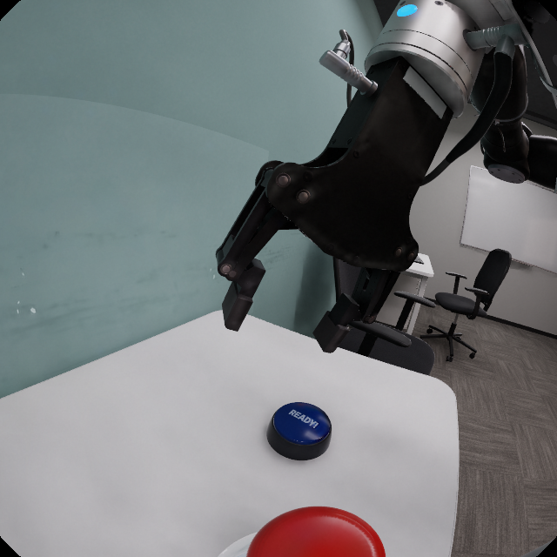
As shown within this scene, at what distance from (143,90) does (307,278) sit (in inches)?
38.62

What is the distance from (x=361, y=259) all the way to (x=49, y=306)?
43.4 cm

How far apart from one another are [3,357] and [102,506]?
0.269 m

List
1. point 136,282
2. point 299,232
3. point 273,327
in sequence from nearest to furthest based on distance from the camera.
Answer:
point 136,282 → point 273,327 → point 299,232

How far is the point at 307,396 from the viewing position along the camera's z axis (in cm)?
39.6

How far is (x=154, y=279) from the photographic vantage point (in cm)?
47.7

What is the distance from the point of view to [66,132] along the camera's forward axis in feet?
0.819

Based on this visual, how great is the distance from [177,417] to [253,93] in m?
0.727

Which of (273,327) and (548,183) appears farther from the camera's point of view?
(273,327)

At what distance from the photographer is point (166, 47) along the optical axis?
12.64 inches

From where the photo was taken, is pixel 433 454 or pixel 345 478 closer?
pixel 345 478

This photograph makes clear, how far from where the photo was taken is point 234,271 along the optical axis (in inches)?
4.24

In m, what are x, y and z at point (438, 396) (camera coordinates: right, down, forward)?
(0.303, 0.224, 0.397)

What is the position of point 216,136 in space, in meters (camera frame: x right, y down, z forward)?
(-0.139, -0.317, 0.513)

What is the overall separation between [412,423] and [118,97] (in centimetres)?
71.0

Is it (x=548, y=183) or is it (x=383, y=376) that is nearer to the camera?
(x=548, y=183)

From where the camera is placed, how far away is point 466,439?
40.00 inches

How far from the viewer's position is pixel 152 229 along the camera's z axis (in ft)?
1.464

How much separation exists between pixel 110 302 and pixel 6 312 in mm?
193

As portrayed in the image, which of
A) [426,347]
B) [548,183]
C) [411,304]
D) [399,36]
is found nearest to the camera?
[399,36]

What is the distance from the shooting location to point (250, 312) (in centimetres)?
82.0

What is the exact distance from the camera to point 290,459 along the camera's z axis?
10.68 inches

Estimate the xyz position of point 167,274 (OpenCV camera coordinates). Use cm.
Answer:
(-22.8, -0.8, 50.4)
